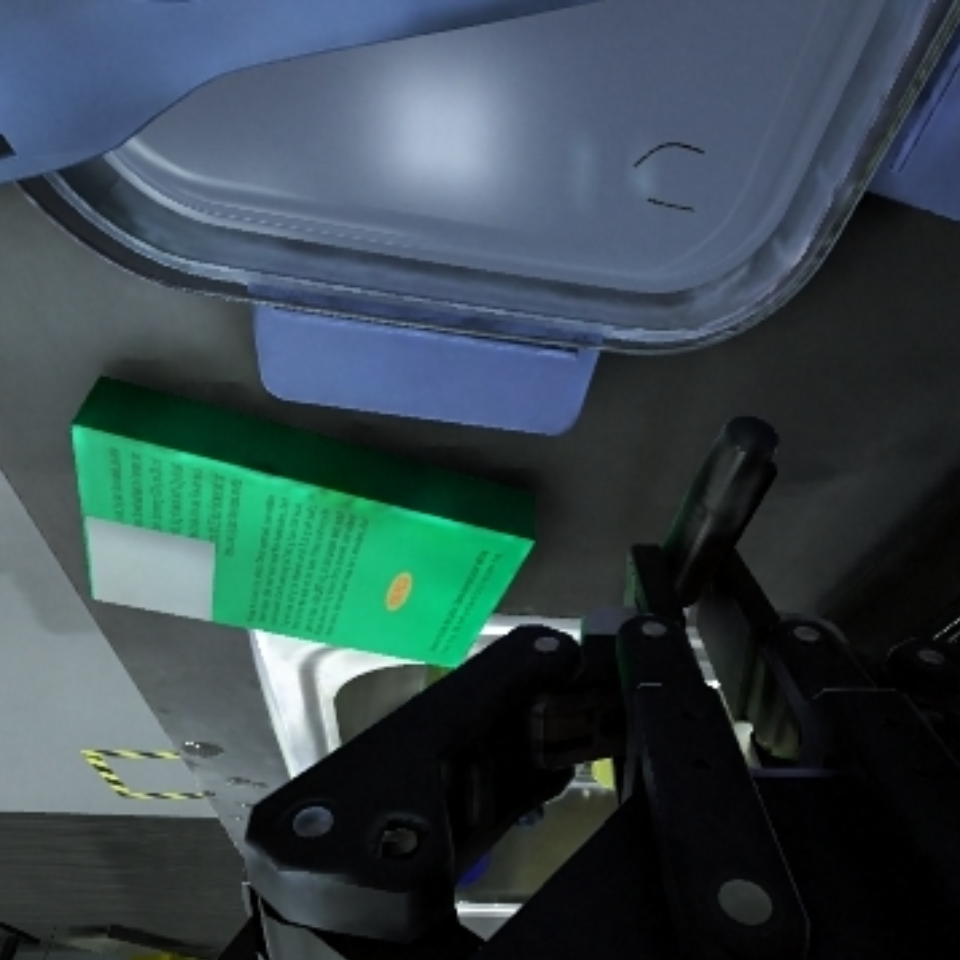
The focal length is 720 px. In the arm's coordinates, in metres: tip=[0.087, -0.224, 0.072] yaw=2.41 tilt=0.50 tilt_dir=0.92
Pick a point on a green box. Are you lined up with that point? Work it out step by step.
Green box: pixel (173, 461)
Where the gripper would land: (675, 570)
Error right in the picture ≈ -0.129 m
Error up in the picture ≈ -0.003 m
Picture right, in the arm's axes = (cos(yaw), sin(yaw)) = (cos(2.41), sin(2.41)) = (-0.744, 0.668)
Picture up, in the arm's axes = (-sin(yaw), cos(yaw)) = (-0.668, -0.744)
Move = error right · picture right + error up · picture up = -0.129 · (-0.744, 0.668) + (-0.003) · (-0.668, -0.744) = (0.098, -0.084) m
Target = tip + move = (0.087, -0.224) + (0.098, -0.084) = (0.185, -0.308) m
Distance to move = √(0.098² + (-0.084)²) = 0.129 m
Lined up (within 0.02 m)? 0.129 ≥ 0.02, so no
